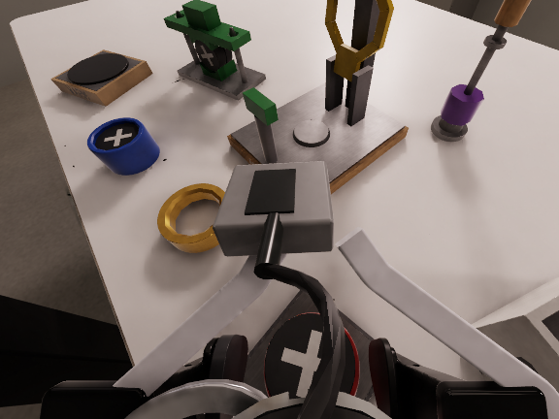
Query: Distance from the collar near (198, 243) to the surface at (429, 117)?
Result: around 34.4 cm
Query: Depth estimate for the blue cylindrical ring near (138, 146), please.
Result: around 32.2 cm
Query: i need the depth for the warming plate near (110, 80)
Result: around 42.7 cm
